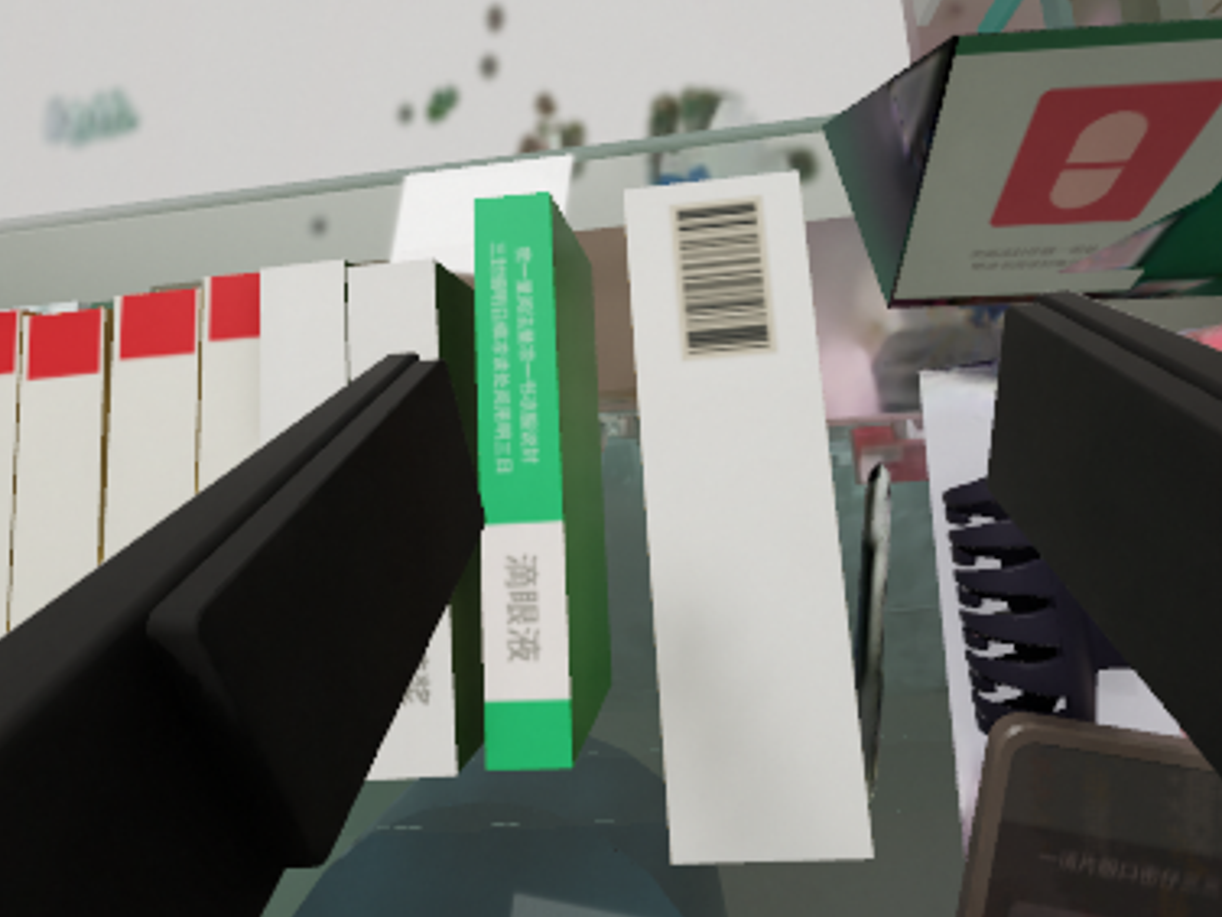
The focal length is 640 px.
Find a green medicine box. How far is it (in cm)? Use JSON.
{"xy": [531, 300], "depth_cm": 17.1}
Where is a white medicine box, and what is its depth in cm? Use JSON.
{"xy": [745, 609], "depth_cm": 12.2}
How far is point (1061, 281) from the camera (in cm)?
21.0
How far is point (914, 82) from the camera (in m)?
0.159
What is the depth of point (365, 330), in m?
0.167
